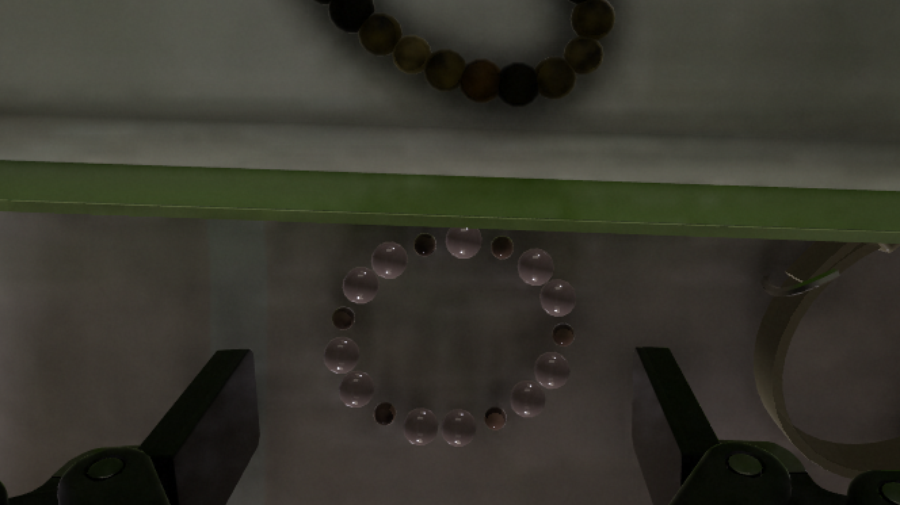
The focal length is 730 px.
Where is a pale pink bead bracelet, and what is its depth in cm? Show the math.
Pixel: (537, 274)
Endpoints: (525, 251), (568, 312)
Span in the image = sqrt((568 - 525)^2 + (312 - 251)^2) = 75 px
Physical span ≈ 1.7 cm
Depth = focal length * physical span / span in the image = 730 * 1.7 / 75 = 16.5 cm
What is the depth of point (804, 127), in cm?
16.8
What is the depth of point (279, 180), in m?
0.123
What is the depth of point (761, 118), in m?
0.168
